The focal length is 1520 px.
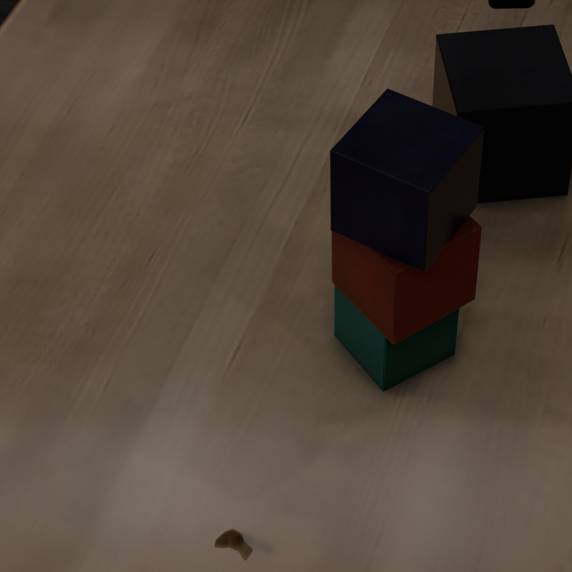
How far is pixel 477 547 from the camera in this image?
0.694 m

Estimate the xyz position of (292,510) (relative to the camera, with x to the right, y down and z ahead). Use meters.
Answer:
(0.003, 0.105, 0.711)

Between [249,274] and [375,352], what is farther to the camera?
[249,274]

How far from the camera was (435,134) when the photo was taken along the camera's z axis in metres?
0.668

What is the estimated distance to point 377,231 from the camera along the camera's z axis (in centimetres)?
68.0

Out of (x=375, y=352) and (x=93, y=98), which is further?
(x=93, y=98)

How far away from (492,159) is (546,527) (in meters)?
0.215

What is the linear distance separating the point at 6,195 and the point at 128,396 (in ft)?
0.542

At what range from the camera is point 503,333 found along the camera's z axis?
78.0 centimetres

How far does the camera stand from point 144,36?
950 mm

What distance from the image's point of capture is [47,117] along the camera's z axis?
2.959 ft

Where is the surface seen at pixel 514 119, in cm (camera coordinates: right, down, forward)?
(12.0, -8.7, 80.0)

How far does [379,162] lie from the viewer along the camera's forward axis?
0.657 m

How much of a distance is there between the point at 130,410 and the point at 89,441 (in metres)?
0.026

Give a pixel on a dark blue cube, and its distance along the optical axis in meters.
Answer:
(414,164), 0.655 meters

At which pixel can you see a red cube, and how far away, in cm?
(450,286), 71.5 cm

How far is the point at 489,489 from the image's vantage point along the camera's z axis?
71.5cm

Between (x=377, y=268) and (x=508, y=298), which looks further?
(x=508, y=298)
